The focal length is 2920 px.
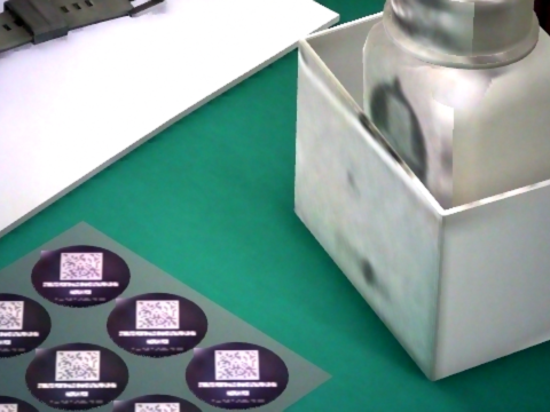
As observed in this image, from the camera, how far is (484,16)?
0.947 meters

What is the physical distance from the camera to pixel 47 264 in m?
1.046

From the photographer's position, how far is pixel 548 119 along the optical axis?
0.973 meters

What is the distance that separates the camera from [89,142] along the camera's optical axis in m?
1.104

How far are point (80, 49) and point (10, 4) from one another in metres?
0.036

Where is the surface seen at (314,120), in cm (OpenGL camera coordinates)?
(1.4, 3.0, -103.7)

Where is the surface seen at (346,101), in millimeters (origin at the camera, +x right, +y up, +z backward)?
(25, 36, -1006)

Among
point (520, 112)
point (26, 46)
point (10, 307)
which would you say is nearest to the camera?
point (520, 112)

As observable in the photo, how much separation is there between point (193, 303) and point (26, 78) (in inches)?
6.00

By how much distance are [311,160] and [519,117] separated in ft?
0.361

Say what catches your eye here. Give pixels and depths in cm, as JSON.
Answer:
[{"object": "white box", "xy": [494, 263], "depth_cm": 98.5}, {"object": "black round sticker", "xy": [70, 268], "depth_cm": 104.5}]

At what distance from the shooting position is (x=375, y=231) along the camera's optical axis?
1013 millimetres

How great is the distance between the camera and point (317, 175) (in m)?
1.048

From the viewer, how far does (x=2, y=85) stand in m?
1.133

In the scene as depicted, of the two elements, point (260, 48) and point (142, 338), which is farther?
point (260, 48)

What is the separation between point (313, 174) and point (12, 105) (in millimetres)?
138

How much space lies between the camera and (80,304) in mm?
1028
